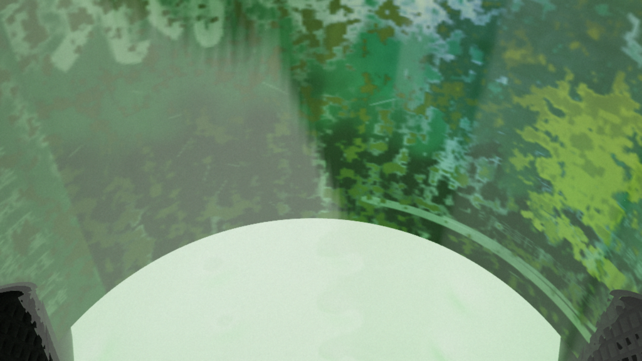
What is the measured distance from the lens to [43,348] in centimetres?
6.1

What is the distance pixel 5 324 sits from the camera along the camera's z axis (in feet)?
0.177

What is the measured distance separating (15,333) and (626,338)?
2.33 inches

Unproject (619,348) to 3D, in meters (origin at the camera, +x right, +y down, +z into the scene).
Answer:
(0.029, 0.016, 0.054)

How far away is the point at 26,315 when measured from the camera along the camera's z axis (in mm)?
57

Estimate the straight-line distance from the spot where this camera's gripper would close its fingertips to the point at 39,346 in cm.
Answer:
3.1

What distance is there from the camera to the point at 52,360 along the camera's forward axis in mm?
63

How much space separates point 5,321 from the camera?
54 mm

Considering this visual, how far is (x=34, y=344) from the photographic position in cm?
5.9

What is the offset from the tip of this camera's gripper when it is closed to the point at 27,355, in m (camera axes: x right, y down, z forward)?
(-0.030, 0.000, -0.011)

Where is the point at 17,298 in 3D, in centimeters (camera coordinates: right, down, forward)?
(-3.0, 1.2, 5.6)

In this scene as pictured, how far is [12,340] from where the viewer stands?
2.17 inches

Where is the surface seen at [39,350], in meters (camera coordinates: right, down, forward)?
(-0.030, 0.018, 0.060)

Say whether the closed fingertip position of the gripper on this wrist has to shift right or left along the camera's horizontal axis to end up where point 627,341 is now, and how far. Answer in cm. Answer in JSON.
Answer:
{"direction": "right", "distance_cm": 3.0}

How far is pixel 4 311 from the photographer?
0.054m

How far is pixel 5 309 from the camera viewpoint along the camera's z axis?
0.177 ft
